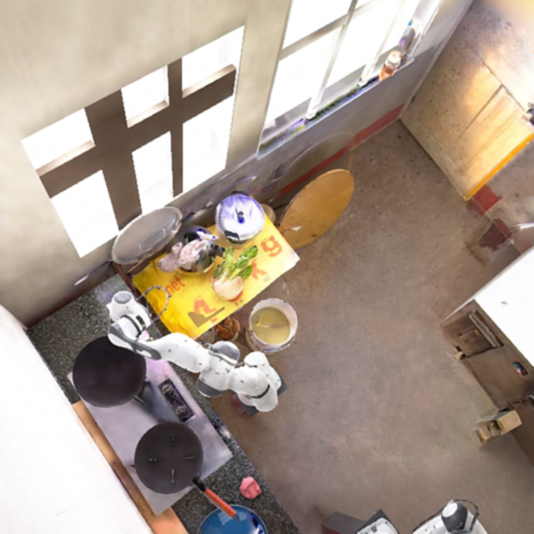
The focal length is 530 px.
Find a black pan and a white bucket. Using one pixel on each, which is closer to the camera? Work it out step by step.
Black pan: pixel (98, 377), depth ≈ 235.6 cm
White bucket: pixel (263, 337), depth ≈ 326.4 cm
Compare the depths: 235.6 < 326.4
Closer to the camera: black pan
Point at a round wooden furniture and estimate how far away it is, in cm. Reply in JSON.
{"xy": [304, 226], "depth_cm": 351.5}
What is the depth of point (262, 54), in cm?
208.4
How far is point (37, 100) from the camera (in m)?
1.48
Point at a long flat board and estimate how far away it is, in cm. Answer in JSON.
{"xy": [161, 524], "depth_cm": 228.3}
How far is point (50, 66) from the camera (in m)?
1.41
